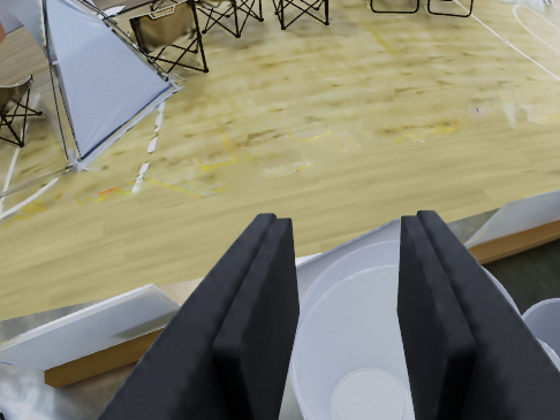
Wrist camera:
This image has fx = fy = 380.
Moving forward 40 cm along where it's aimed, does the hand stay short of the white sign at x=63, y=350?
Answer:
No.
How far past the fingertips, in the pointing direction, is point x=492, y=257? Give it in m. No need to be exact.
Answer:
0.36 m.
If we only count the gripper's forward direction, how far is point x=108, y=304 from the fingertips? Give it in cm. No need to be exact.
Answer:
16 cm.
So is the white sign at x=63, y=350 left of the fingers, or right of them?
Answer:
Left.
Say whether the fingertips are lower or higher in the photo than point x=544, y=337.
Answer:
Higher.
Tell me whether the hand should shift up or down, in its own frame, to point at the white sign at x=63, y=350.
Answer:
Down.
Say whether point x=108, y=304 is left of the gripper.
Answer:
Yes.
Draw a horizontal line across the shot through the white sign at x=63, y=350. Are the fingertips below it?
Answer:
No.
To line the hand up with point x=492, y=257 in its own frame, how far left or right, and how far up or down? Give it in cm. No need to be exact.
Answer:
19 cm right / 16 cm down.
